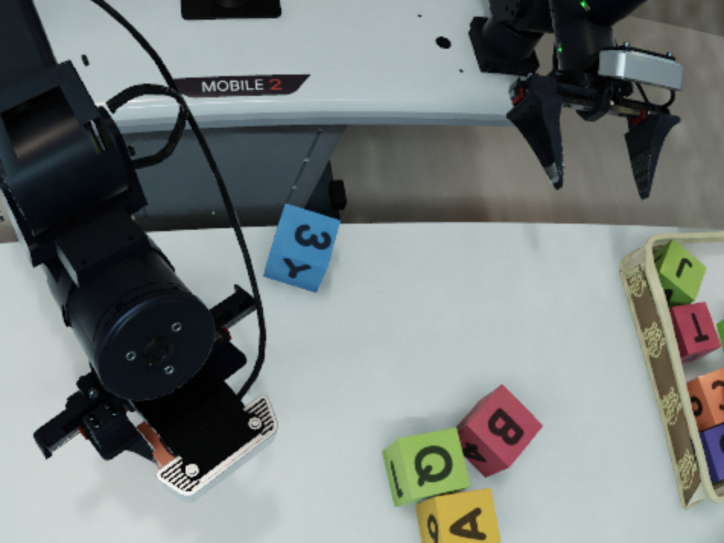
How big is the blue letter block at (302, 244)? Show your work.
Actual size ≈ 7.0 cm
Edge pixels: (290, 285), (313, 211)
Apparent size = √((313 − 290)² + (285 − 211)²) = 77 px
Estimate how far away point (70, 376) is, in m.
0.591
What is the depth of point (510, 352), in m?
0.654
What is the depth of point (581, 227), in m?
0.709
